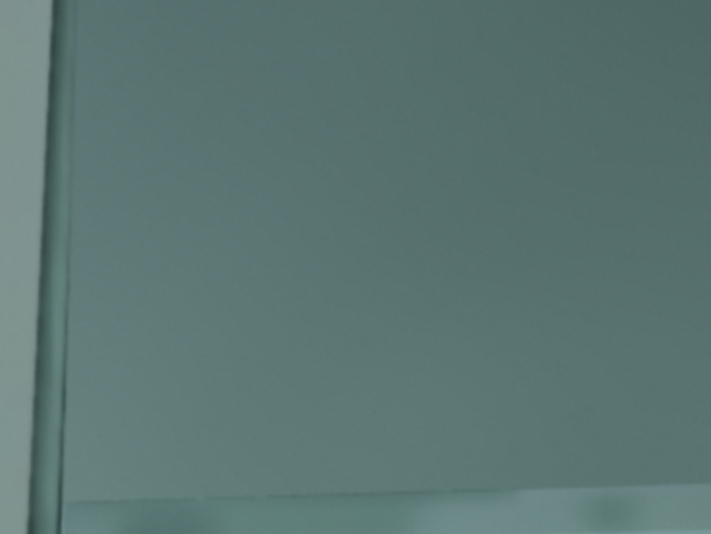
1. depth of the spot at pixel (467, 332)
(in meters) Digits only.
2.80
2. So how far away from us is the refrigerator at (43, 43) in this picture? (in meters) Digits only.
2.93
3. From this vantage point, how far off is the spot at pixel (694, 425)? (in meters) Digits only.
2.75
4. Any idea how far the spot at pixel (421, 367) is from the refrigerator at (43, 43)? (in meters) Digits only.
0.42
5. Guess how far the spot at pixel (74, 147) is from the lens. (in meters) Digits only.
2.89
